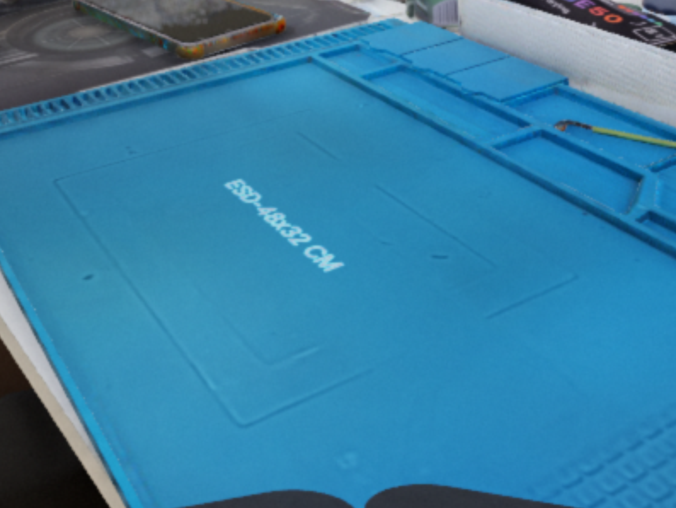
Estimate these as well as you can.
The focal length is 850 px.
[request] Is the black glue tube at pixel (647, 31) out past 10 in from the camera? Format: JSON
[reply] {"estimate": true}
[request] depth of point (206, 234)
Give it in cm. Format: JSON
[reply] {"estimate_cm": 35.7}
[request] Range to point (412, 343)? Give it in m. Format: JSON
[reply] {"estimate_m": 0.293}
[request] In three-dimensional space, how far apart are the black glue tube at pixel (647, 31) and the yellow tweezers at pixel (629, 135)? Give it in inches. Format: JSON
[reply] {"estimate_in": 2.9}
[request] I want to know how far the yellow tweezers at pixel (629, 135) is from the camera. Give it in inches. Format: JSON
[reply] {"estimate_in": 16.5}
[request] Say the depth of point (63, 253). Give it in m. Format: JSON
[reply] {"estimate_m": 0.347}
